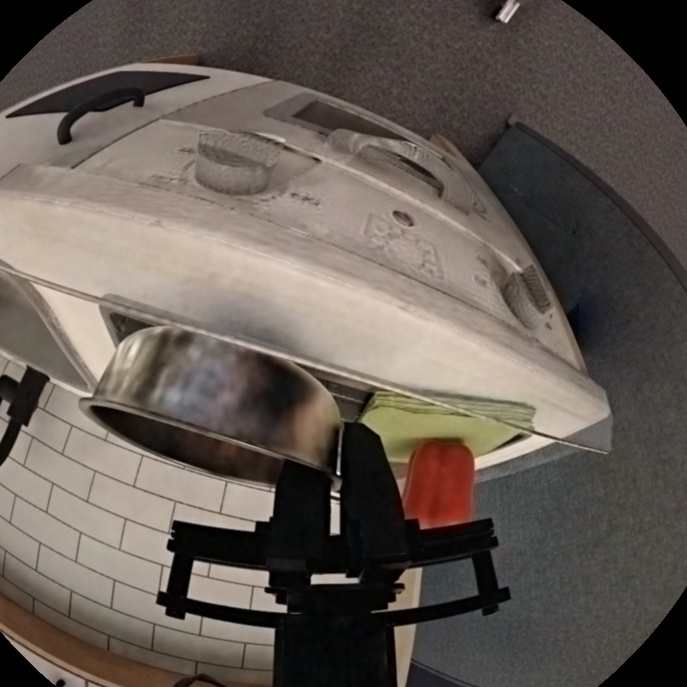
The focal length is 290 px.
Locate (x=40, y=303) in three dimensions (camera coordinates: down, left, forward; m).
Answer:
(-0.026, 0.171, 0.102)

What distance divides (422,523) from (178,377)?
14.7 cm

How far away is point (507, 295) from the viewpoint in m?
0.158

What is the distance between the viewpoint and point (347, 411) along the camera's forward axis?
0.160 meters

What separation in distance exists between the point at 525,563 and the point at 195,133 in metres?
0.565

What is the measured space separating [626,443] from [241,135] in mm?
435

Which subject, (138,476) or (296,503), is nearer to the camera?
(296,503)

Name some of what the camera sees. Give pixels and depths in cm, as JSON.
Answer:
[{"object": "gray stove knob", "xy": [240, 166], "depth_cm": 9.8}, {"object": "oven door", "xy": [350, 127], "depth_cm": 24.6}]

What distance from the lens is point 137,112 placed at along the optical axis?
13.0 cm

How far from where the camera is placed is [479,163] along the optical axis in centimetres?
59.5

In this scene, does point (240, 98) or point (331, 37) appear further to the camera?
point (331, 37)

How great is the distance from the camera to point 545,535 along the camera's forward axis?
0.266 meters

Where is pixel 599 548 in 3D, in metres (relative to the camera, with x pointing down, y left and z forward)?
(0.229, -0.304, 0.187)

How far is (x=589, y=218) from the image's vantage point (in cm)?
31.1

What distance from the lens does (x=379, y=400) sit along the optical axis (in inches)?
5.40

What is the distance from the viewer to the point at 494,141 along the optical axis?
53.8 cm

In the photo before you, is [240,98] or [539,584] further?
[539,584]

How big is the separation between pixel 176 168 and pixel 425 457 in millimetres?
204
